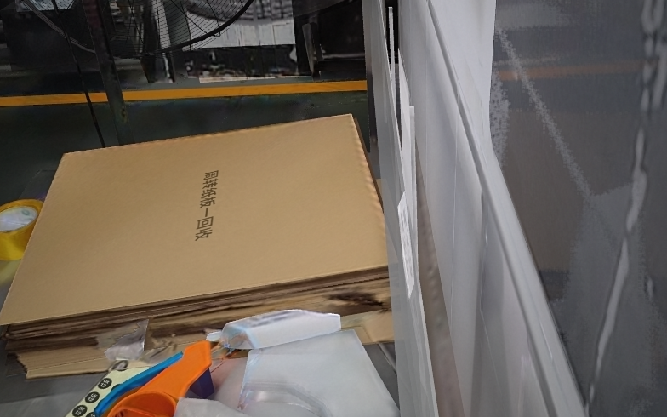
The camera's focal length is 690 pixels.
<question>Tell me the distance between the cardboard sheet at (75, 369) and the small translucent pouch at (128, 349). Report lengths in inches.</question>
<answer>about 3.0 inches</answer>
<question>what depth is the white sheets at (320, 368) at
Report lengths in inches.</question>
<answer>about 35.7 inches</answer>
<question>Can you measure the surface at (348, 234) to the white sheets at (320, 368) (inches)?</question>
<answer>about 8.4 inches</answer>
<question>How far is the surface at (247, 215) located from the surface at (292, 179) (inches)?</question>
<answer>about 4.6 inches</answer>
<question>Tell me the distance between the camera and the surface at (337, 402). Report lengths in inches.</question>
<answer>about 34.0 inches</answer>
